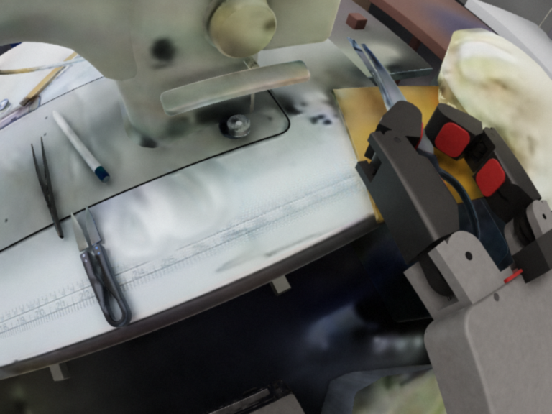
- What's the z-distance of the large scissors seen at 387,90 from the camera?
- Approx. 264 millimetres
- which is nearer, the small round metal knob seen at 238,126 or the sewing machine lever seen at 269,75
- The sewing machine lever
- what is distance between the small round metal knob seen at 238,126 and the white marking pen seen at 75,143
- Approx. 162 millimetres
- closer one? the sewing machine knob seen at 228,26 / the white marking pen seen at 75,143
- The sewing machine knob
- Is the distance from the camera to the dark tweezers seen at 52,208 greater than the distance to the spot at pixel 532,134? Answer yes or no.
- No
